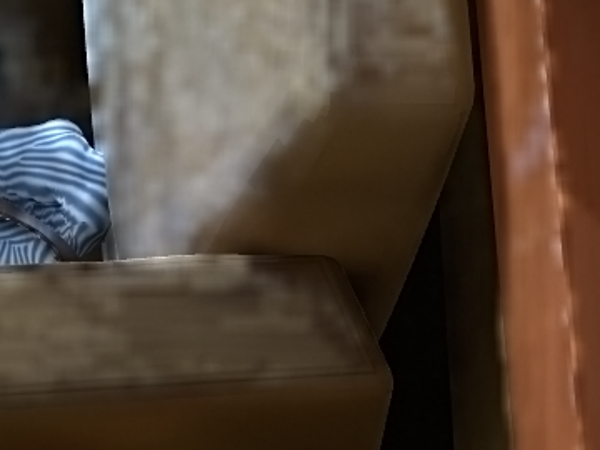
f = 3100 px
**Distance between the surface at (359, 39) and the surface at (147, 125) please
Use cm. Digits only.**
25

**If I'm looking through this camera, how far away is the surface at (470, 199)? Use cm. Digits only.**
232

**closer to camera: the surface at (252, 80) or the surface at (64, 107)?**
surface at (252, 80)

